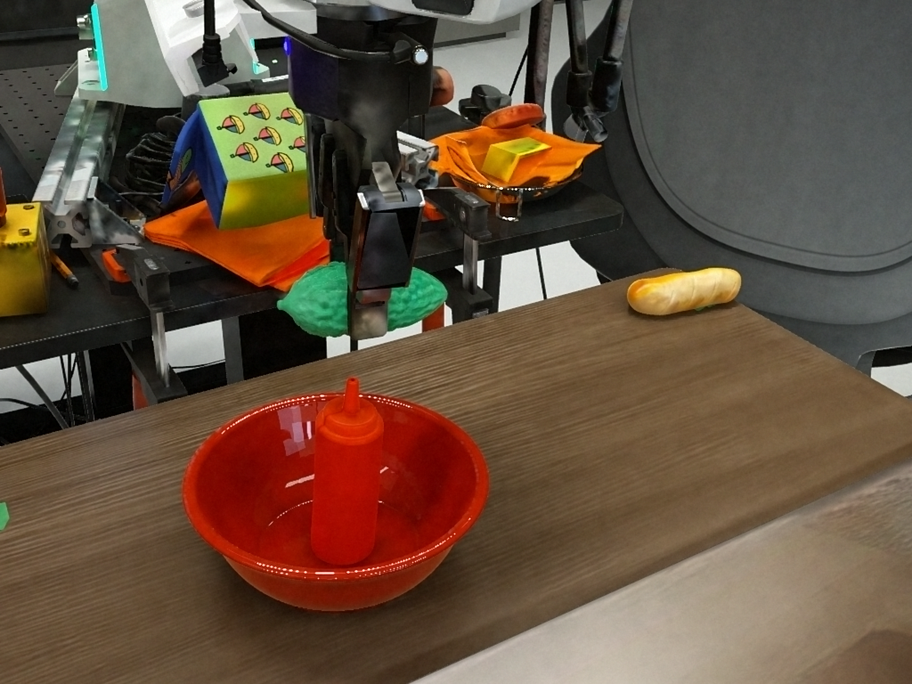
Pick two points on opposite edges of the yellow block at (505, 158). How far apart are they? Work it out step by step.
True size: about 5.7 cm
Opposite edges: (485, 175), (531, 139)
Size in the image = sqrt((531 - 485)^2 + (175 - 139)^2) = 58 px
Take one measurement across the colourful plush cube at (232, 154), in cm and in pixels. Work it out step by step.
True size: about 9.8 cm
Opposite edges: (229, 98), (237, 228)
Size in the image = sqrt((237 - 229)^2 + (228 - 98)^2) = 130 px
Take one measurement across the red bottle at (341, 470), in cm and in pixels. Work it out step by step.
True size: about 3.4 cm
Opposite edges: (314, 469), (380, 472)
Size in the image = sqrt((380 - 314)^2 + (472 - 469)^2) = 66 px
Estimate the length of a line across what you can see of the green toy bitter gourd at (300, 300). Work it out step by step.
True size: about 3.9 cm
Opposite edges: (276, 302), (346, 299)
Size in the image = sqrt((346 - 276)^2 + (302 - 299)^2) = 70 px
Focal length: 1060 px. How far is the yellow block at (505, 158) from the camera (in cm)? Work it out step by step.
Depth = focal length * true size / size in the image = 1060 * 5.7 / 58 = 104.2 cm
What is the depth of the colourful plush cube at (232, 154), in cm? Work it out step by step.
Depth = focal length * true size / size in the image = 1060 * 9.8 / 130 = 79.9 cm
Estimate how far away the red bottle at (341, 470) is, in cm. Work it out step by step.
Depth = focal length * true size / size in the image = 1060 * 3.4 / 66 = 54.6 cm
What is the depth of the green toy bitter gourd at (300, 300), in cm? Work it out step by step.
Depth = focal length * true size / size in the image = 1060 * 3.9 / 70 = 59.1 cm
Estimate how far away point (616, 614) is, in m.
0.368
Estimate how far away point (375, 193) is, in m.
0.504
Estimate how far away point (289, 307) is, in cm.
58.3
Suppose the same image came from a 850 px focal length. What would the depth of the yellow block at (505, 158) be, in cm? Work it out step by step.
Depth = focal length * true size / size in the image = 850 * 5.7 / 58 = 83.5 cm
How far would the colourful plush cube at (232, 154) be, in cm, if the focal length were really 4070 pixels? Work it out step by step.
Depth = focal length * true size / size in the image = 4070 * 9.8 / 130 = 306.8 cm
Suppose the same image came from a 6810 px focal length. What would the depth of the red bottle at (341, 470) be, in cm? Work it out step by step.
Depth = focal length * true size / size in the image = 6810 * 3.4 / 66 = 350.8 cm
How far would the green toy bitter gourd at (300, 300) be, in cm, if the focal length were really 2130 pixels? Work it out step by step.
Depth = focal length * true size / size in the image = 2130 * 3.9 / 70 = 118.7 cm
